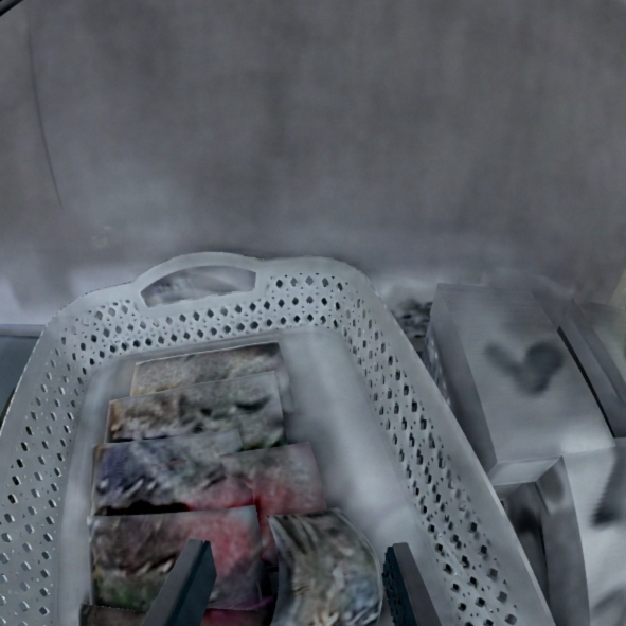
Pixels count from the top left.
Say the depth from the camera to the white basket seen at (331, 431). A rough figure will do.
About 22 cm

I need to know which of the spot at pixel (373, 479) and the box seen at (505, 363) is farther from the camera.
The spot at pixel (373, 479)

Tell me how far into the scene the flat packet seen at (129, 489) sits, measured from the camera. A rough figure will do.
About 17 cm

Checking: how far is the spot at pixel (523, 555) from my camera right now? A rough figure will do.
About 9 cm

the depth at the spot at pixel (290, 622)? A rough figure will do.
About 11 cm

